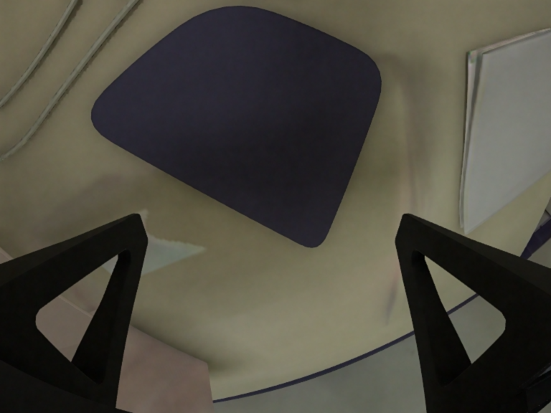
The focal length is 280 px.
| nearest pick (the spot at (231,13), the spot at (223,120)) | The spot at (231,13). |
| the white cable at (79,67) distance to camera | 0.081 metres. |
| point-to-point distance the spot at (231,13)–the white cable at (79,67) | 0.064 metres. |
